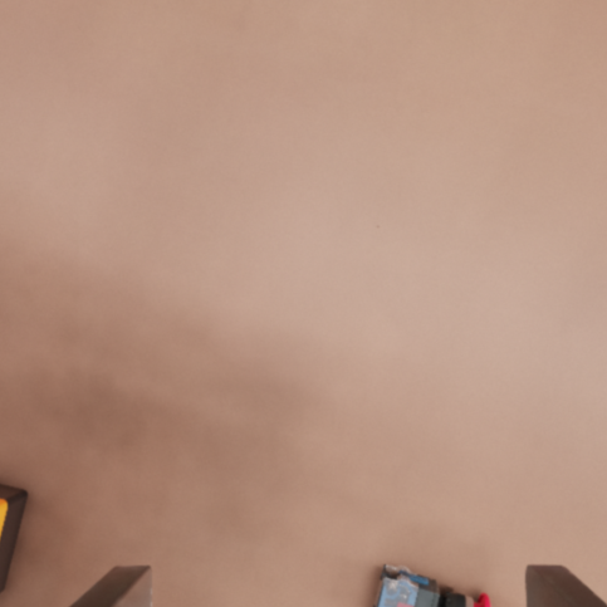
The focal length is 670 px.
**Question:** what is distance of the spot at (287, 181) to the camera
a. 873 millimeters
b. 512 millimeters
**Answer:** b

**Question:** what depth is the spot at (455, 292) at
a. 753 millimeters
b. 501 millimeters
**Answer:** b

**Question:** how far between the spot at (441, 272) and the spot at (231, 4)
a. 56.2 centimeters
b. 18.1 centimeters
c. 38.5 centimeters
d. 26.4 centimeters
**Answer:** d

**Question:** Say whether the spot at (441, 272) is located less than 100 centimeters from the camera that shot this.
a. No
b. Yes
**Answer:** b

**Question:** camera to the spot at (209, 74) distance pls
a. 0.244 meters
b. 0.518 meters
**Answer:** b

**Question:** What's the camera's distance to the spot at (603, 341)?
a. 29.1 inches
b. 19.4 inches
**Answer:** b

